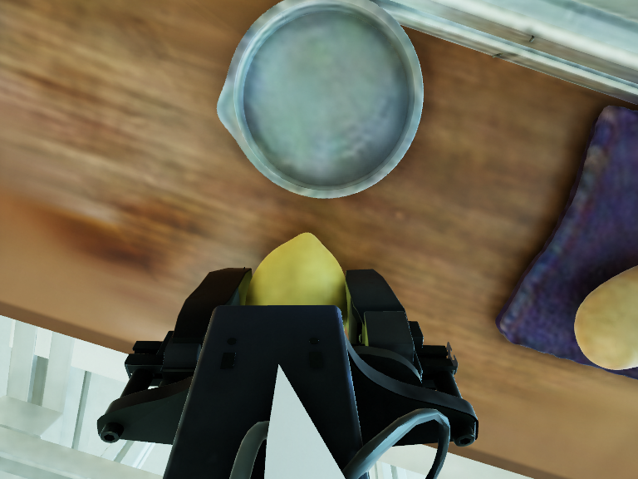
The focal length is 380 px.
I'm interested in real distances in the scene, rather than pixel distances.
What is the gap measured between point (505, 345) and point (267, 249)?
0.12 metres

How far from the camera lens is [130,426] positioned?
0.326ft

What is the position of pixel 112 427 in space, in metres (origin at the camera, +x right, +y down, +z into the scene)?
(-0.053, 0.048, 0.098)

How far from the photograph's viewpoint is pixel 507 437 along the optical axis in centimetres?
19.7

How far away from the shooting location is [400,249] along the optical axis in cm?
17.5

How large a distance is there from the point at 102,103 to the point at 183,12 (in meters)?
0.05

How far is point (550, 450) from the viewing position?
0.20 m

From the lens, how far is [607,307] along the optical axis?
0.14 meters

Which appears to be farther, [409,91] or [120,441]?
[120,441]

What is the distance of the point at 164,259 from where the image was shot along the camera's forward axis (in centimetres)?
18.2

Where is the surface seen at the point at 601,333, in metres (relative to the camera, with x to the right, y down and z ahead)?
(0.098, 0.032, 0.133)

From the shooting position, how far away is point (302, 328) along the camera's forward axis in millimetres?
75

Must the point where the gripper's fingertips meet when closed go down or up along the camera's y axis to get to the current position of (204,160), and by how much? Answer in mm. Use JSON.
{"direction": "up", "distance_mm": 55}

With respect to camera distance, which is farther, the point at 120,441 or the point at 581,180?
the point at 120,441

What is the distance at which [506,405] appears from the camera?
19.2cm

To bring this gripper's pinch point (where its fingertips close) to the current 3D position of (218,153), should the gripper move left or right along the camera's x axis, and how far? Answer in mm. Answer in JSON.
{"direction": "left", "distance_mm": 36}

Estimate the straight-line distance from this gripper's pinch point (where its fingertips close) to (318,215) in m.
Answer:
0.04

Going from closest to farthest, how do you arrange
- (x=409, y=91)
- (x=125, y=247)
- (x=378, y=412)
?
1. (x=378, y=412)
2. (x=409, y=91)
3. (x=125, y=247)

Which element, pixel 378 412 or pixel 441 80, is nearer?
pixel 378 412

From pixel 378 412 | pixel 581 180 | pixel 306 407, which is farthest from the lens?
pixel 581 180

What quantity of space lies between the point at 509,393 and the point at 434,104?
14.4 centimetres

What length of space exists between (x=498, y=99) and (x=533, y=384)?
13.6 centimetres

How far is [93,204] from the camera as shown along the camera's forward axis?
0.582 feet

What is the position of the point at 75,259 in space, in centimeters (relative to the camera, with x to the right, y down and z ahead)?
(-11.8, 0.9, 18.5)

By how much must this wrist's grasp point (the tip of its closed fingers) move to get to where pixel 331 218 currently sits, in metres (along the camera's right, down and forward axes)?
(0.015, -0.029, 0.014)

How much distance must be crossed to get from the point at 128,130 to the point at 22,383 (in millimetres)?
173

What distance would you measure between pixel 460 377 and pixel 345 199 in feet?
0.35
